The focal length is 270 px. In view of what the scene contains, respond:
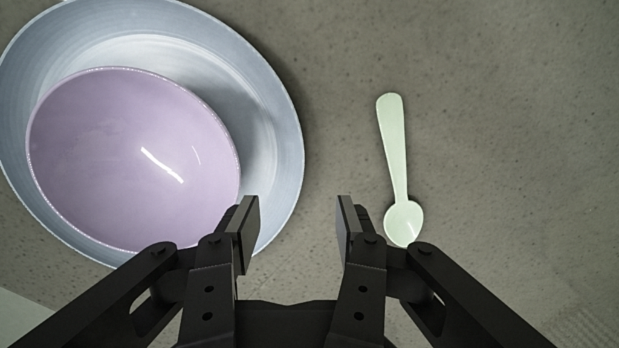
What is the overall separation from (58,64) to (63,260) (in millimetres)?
190

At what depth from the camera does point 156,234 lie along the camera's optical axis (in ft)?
0.732

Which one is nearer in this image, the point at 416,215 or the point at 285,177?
the point at 285,177

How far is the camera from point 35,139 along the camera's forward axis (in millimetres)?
178

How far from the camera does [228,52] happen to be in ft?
0.695

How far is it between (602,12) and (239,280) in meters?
0.417

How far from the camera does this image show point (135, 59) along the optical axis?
211mm

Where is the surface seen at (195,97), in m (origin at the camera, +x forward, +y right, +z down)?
(0.173, -0.072, -0.048)

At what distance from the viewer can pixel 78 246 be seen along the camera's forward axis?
244mm

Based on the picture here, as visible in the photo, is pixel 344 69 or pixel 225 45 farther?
pixel 344 69

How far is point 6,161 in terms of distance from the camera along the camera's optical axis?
21.3 cm

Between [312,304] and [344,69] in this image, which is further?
[344,69]

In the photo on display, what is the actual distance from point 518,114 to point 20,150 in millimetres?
430

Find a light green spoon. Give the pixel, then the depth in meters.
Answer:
(409, 217), 0.284 meters

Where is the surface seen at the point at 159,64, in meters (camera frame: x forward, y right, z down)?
(0.214, -0.117, -0.086)

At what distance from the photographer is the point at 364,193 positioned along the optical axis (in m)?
0.274

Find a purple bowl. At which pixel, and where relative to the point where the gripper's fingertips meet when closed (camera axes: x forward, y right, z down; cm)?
[113,179], offset (8.0, -15.3, -1.7)

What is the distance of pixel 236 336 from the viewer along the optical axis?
0.222 ft

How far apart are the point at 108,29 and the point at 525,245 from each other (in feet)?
1.486
